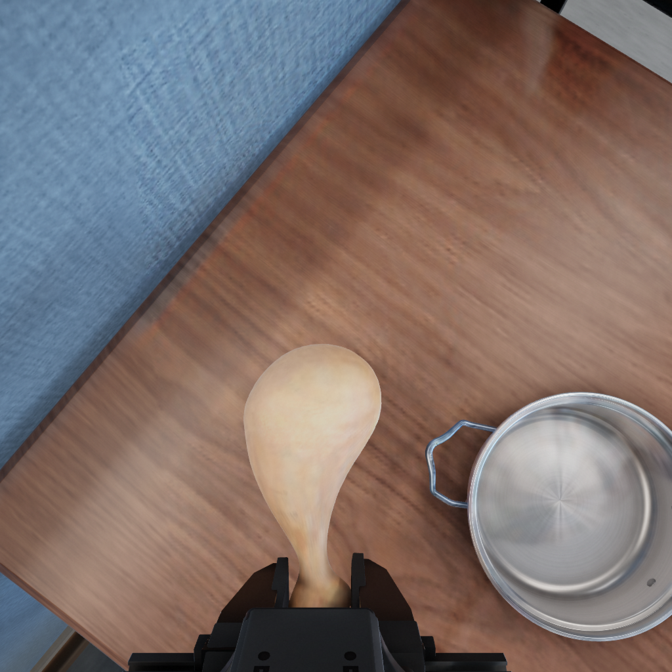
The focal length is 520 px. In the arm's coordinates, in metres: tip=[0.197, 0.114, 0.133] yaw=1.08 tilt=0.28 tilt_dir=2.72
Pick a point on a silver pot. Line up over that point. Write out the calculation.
Silver pot: at (558, 520)
Going straight down, the gripper lands at: (327, 538)
Offset right in the image ≈ 0.106 m
Offset up in the image ≈ 0.009 m
Image right, in the arm's axes = (cos(yaw), sin(yaw)) = (cos(1.08), sin(1.08)) = (0.471, 0.882)
Image up, in the arm's axes = (-sin(yaw), cos(yaw)) = (-0.882, 0.471)
Move = offset right × image right + offset up × image up = 0.106 × (0.471, 0.882) + 0.009 × (-0.882, 0.471) = (0.042, 0.098) m
New position = tip + move = (0.197, 0.114) + (0.042, 0.098) = (0.239, 0.212) m
Distance to move = √(0.042² + 0.098²) = 0.107 m
Lined up already (within 0.02 m)? 0.107 ≥ 0.02, so no
